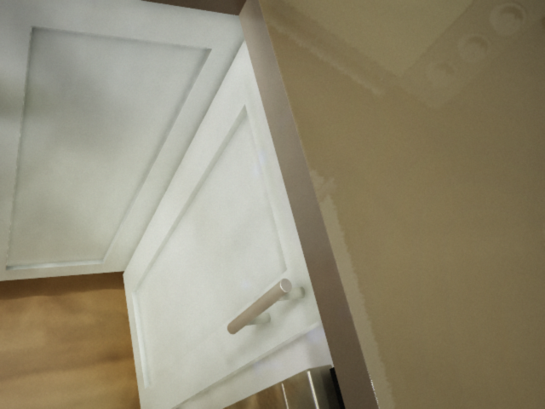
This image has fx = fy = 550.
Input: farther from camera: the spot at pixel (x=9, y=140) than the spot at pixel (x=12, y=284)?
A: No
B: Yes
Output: A
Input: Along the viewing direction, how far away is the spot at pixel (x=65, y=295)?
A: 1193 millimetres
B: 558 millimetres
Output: A
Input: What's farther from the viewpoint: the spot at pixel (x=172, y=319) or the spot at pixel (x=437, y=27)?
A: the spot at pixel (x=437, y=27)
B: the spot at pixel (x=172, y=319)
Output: B
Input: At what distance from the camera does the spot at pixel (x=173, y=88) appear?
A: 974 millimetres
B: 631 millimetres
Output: B
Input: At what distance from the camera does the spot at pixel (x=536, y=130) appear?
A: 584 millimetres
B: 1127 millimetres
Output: A
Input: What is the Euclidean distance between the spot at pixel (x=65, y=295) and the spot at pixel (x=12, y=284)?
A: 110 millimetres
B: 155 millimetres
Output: A
